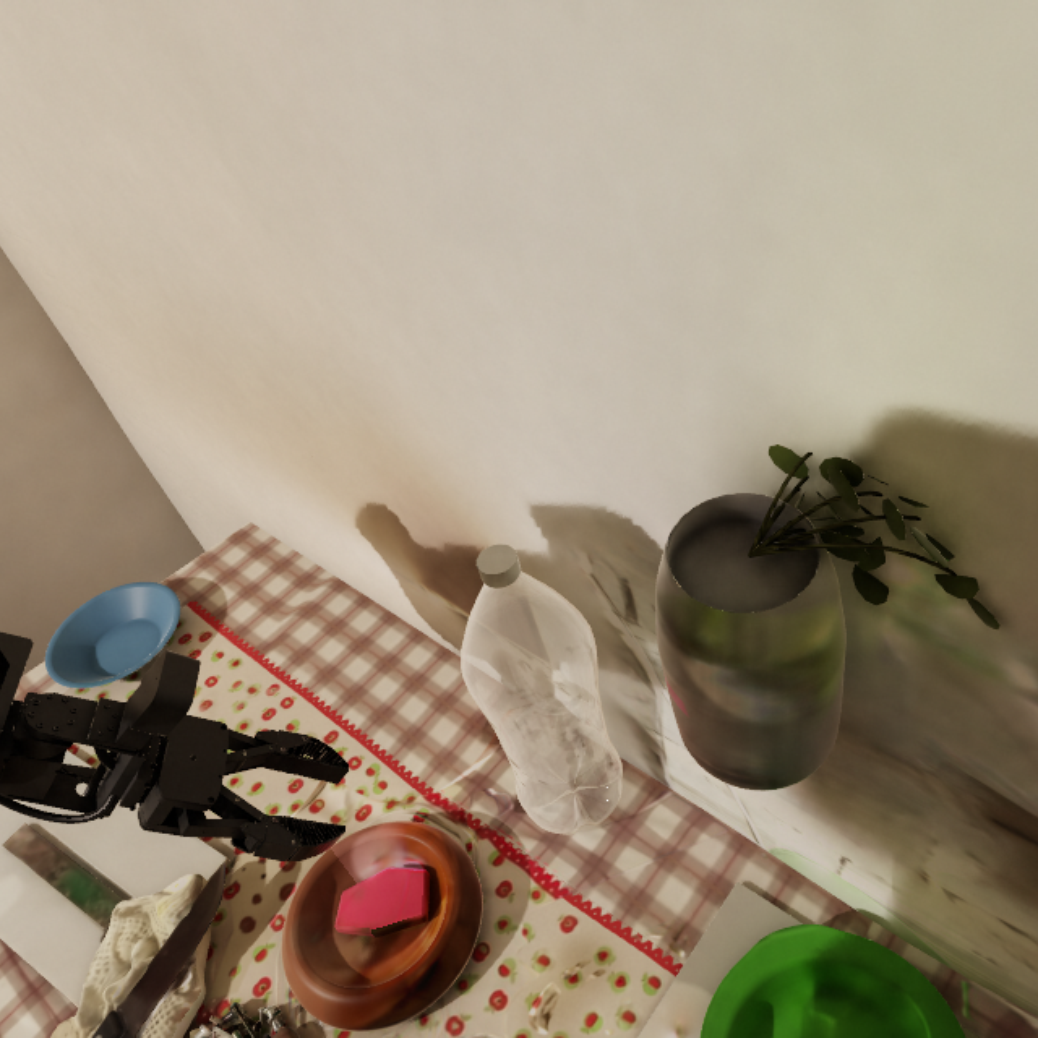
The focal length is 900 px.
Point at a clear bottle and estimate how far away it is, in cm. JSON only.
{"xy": [527, 659], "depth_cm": 69.3}
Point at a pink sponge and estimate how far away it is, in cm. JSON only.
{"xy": [385, 902], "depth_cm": 83.2}
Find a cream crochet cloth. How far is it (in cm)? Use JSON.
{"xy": [125, 967], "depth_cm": 83.8}
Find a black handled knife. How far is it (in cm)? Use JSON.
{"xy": [128, 1020], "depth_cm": 80.1}
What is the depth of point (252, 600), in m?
1.189
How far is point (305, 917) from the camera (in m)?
0.833
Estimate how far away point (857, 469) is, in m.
0.426
